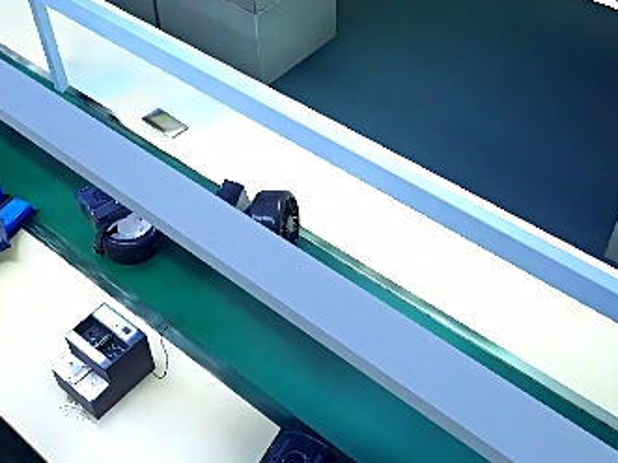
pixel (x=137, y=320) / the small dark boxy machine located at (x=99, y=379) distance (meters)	0.2
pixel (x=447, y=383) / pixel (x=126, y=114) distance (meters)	1.7
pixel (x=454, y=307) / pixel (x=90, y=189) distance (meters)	0.9
